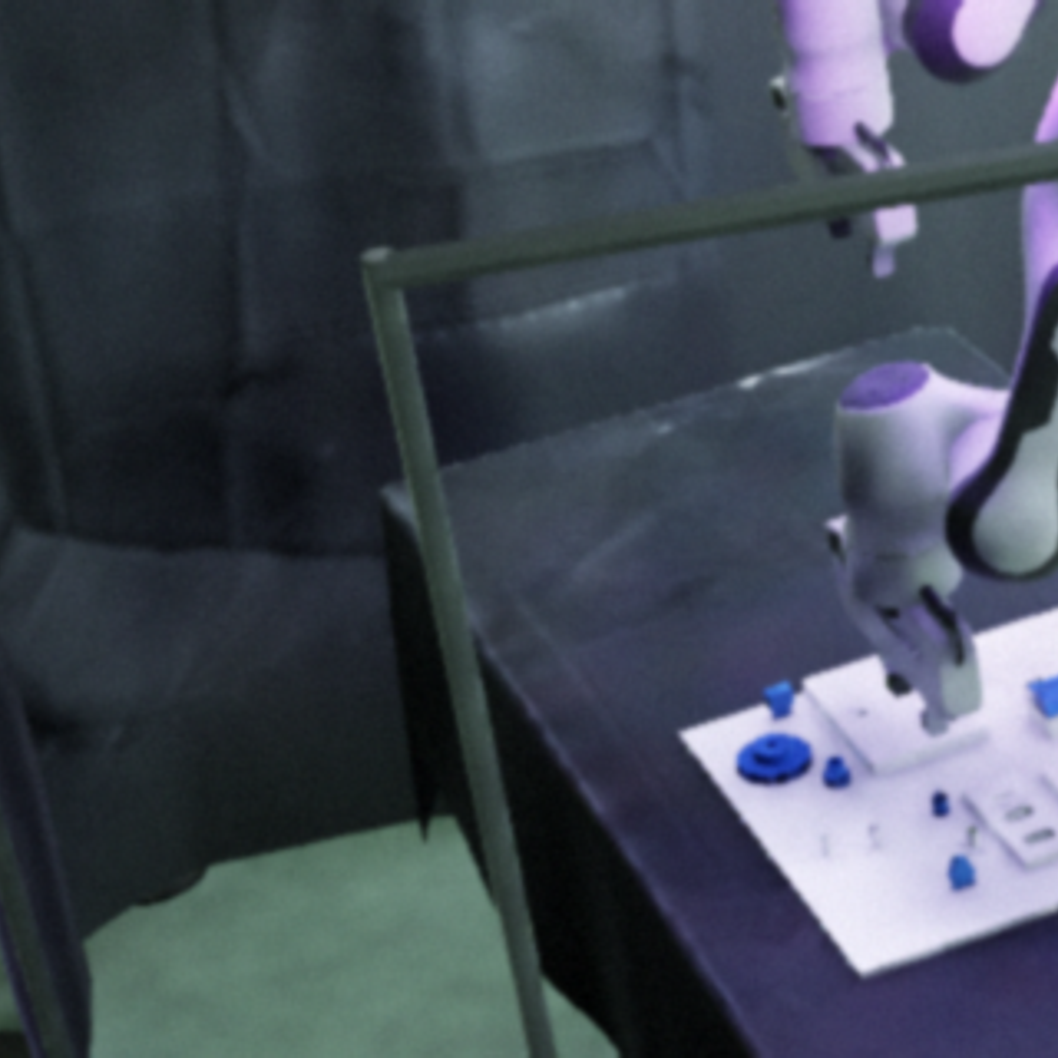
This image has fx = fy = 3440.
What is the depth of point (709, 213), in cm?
158.5
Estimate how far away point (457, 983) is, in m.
3.879
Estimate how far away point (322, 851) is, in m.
4.153
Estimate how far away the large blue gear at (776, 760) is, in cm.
283.6
